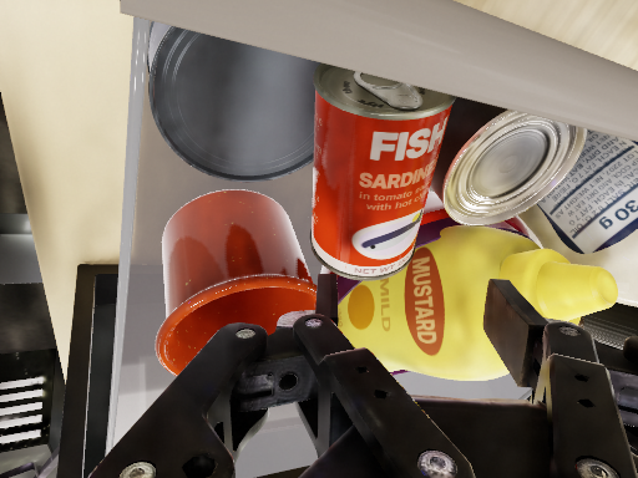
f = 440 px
is the spot at (386, 178) closer than 0.08 m to the camera
Yes or no? Answer: No.
How far does the spot at (45, 126) lie from the point of view of this shot? Round it. Answer: About 0.21 m.
Quick one: depth of the spot at (29, 321)? Round it. Answer: About 1.59 m.
What's the camera depth reading for the spot at (489, 466)? Round it. Answer: About 0.08 m.
What's the camera depth reading for the spot at (287, 239)? Round it. Answer: About 0.24 m.
Find the depth of the spot at (216, 137). Round it. Answer: About 0.19 m.
